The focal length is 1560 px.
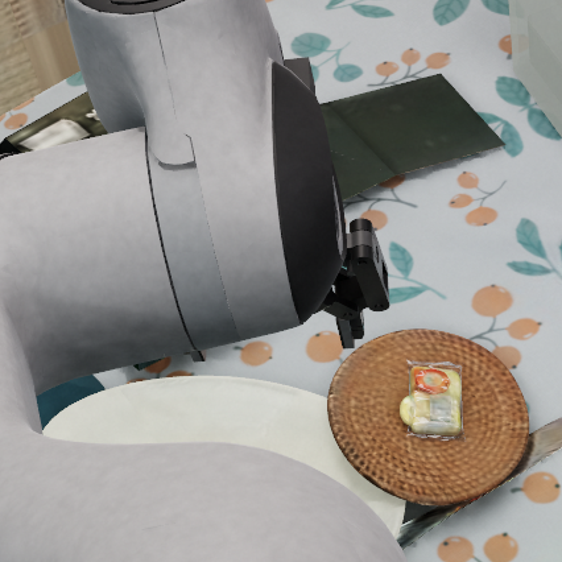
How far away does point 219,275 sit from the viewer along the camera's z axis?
606 millimetres

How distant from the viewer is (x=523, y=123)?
1230mm

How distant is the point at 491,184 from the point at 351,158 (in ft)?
0.366

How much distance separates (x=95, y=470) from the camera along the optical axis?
0.468 metres

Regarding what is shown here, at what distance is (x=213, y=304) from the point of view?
2.009 ft

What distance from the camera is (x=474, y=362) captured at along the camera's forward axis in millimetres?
1078

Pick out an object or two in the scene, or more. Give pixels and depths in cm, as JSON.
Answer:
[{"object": "dark green cardboard box", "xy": [368, 140], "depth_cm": 123.2}]

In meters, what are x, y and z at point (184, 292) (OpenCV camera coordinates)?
(-0.038, 0.004, 0.608)

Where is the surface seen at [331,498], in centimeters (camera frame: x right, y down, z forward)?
(1.4, 6.0, 44.3)

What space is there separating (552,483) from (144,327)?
18.68 inches

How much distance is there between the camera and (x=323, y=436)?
41.62 inches

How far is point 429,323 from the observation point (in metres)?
1.116

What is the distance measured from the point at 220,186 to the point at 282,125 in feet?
0.131

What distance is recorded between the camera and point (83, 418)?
1.087m

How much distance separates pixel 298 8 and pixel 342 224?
0.731 meters

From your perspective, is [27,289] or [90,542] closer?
[90,542]
